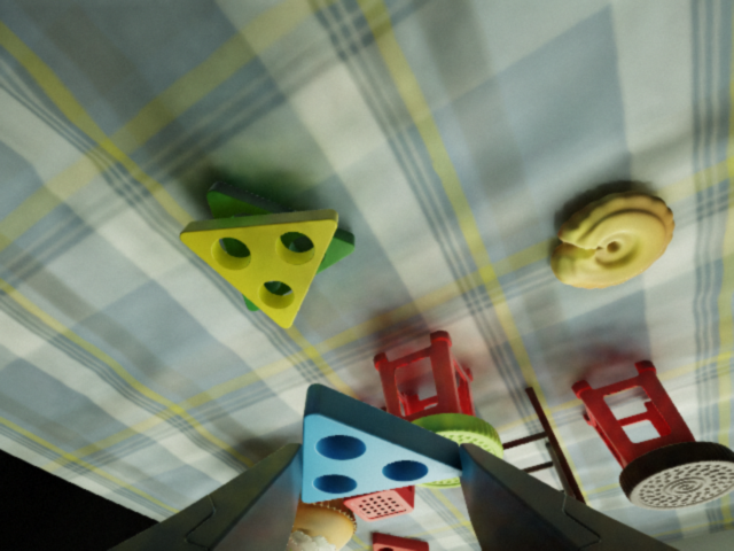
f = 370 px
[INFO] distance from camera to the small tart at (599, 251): 13.8 centimetres
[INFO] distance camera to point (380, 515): 19.0 centimetres
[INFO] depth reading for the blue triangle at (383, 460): 10.0 centimetres
